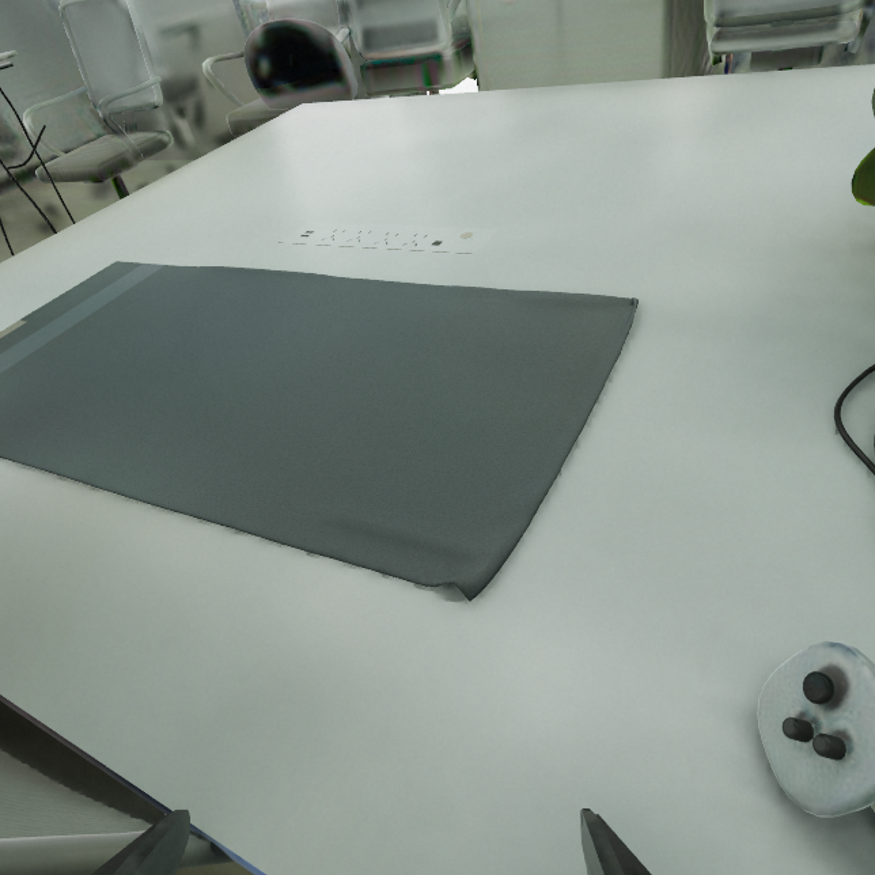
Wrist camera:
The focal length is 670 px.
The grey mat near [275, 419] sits 17 inches from the gripper's fingertips.
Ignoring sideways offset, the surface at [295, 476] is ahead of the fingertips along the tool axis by 13 inches.
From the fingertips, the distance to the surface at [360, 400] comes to 16 inches.
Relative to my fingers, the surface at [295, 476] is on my left.
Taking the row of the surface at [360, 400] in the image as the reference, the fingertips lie below it.
